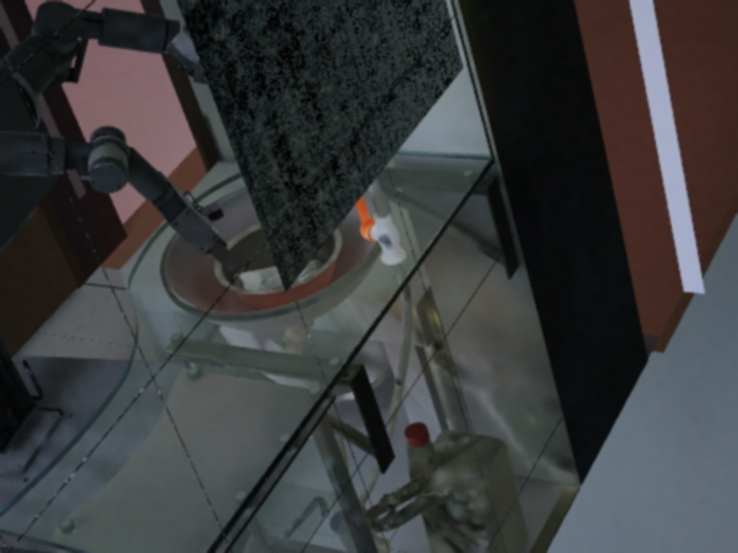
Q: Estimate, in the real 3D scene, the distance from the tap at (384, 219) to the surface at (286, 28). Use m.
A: 0.4
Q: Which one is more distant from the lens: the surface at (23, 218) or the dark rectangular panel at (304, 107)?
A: surface at (23, 218)
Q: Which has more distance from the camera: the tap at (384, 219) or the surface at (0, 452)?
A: surface at (0, 452)
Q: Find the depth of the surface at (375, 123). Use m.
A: 2.4
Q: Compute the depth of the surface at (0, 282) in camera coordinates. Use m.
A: 4.0
